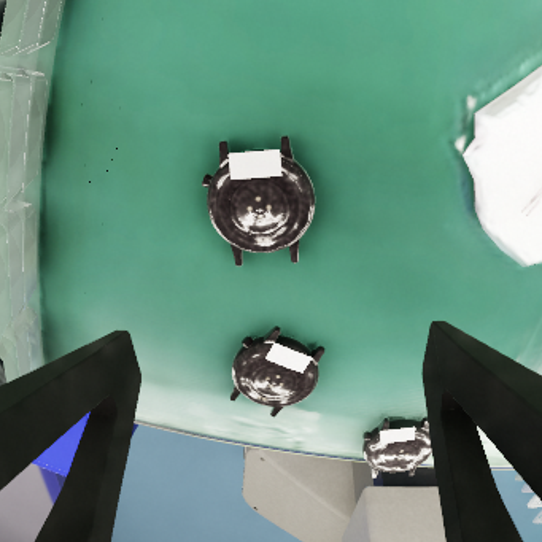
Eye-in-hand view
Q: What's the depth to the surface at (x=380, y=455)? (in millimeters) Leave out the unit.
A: 248
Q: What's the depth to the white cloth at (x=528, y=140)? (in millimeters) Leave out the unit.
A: 160
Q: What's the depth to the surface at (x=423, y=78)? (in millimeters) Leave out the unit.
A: 160
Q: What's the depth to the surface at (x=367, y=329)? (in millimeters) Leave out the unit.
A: 219
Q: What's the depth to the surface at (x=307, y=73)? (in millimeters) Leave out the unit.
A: 164
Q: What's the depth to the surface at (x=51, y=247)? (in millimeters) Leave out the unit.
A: 209
